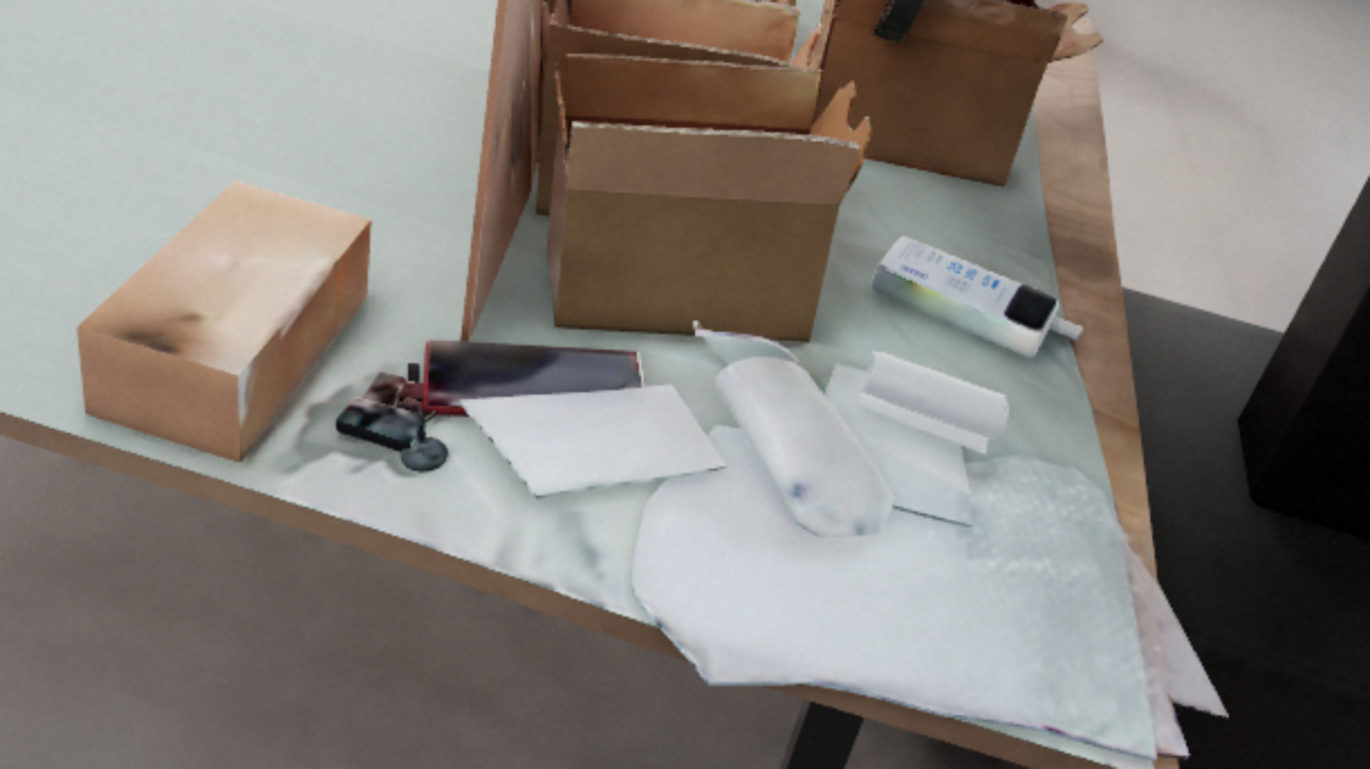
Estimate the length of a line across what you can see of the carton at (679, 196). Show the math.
Actual size: about 22.1 cm
Edges: (551, 189), (840, 206)
Size in the image = sqrt((840 - 551)^2 + (206 - 189)^2) = 289 px
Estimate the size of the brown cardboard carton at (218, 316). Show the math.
Actual size: about 20.9 cm
Edges: (133, 430), (306, 202)
Size in the image = sqrt((306 - 133)^2 + (430 - 202)^2) = 286 px
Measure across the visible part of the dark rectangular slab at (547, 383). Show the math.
Actual size: about 14.6 cm
Edges: (423, 376), (625, 388)
Size in the image = sqrt((625 - 423)^2 + (388 - 376)^2) = 202 px
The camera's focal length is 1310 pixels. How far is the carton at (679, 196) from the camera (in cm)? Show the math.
Depth = focal length * actual size / size in the image = 1310 * 22.1 / 289 = 100.2 cm
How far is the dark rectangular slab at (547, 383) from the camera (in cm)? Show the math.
Depth = focal length * actual size / size in the image = 1310 * 14.6 / 202 = 94.7 cm
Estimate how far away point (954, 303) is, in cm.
109.7
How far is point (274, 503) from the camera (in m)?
0.844
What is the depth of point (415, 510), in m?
0.845
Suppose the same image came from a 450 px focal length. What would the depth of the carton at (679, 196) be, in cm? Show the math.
Depth = focal length * actual size / size in the image = 450 * 22.1 / 289 = 34.4 cm
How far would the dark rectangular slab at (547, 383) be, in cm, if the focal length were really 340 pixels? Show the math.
Depth = focal length * actual size / size in the image = 340 * 14.6 / 202 = 24.6 cm
